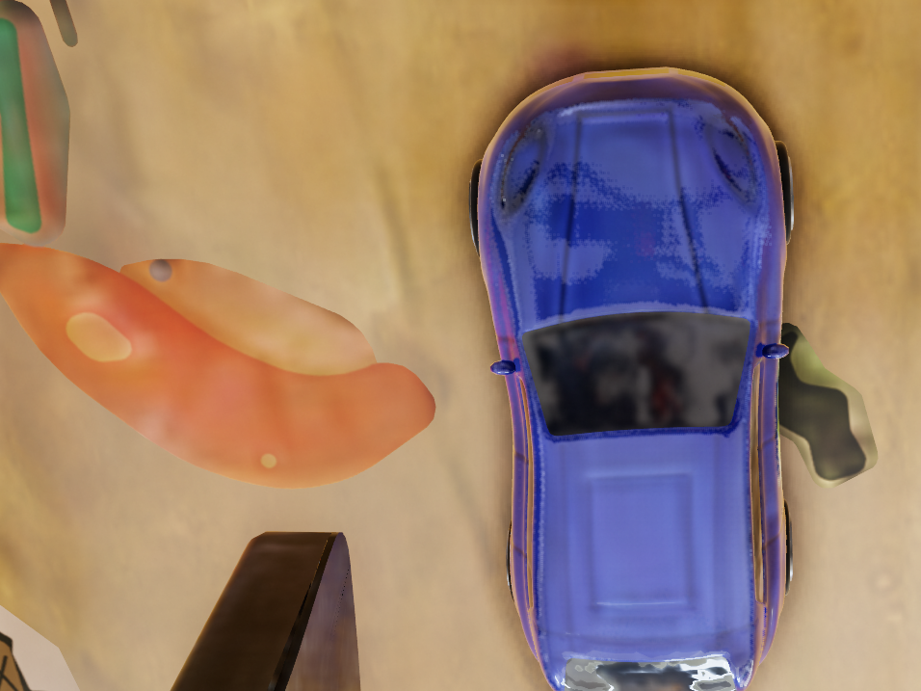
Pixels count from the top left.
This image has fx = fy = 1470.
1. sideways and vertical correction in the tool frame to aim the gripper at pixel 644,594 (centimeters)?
You'd move 0.2 cm left and 1.5 cm down.
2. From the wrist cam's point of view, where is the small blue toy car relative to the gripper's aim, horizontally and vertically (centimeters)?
It needs 0.1 cm left and 1.9 cm up.
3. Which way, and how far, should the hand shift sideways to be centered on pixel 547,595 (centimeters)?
1.2 cm left, more or less.
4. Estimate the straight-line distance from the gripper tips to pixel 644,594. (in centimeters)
roughly 3.7 cm
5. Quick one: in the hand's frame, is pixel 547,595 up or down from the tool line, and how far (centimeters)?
Move the gripper 1.6 cm down.
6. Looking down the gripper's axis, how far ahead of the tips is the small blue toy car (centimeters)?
3.7 cm along the approach axis.
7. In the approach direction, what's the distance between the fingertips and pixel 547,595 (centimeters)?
About 3.5 cm, forward only.
